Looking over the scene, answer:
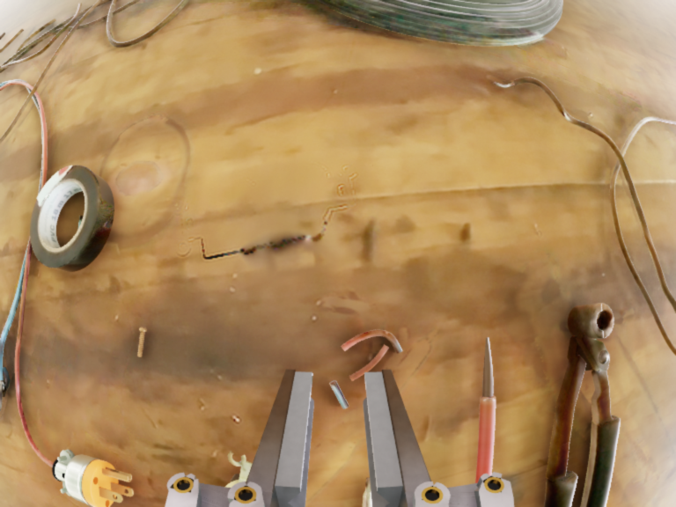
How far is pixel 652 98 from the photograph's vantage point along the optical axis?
207 millimetres

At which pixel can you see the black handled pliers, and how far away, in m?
[562,481], 0.135 m

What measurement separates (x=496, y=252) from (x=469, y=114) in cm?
8.9

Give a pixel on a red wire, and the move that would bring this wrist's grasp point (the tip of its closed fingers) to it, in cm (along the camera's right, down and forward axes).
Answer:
(28, 437), offset (-21.8, 6.8, 0.1)

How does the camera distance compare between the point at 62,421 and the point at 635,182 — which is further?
the point at 635,182

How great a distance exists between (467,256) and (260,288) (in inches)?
4.40

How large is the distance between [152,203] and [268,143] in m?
0.078

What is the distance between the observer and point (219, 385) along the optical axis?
0.163 meters

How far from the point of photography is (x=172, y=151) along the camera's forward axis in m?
0.189

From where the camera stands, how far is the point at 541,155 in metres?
0.190

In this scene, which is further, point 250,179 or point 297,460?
point 250,179

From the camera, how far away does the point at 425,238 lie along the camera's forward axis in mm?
178

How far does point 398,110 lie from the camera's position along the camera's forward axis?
0.194 metres

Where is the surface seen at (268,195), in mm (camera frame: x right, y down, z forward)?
(-38, -32, 183)

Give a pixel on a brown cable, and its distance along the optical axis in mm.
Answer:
(612, 143), 167 mm

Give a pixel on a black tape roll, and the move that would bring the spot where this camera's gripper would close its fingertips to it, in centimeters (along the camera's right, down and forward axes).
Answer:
(102, 224), offset (-14.0, -7.8, 2.6)

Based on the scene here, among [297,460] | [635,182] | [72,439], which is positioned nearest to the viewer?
[297,460]

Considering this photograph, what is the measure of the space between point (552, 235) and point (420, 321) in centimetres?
10.0

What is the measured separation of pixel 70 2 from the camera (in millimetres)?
234

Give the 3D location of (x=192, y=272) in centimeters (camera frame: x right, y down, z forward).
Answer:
(-7.9, 1.0, 17.4)

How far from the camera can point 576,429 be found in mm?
156
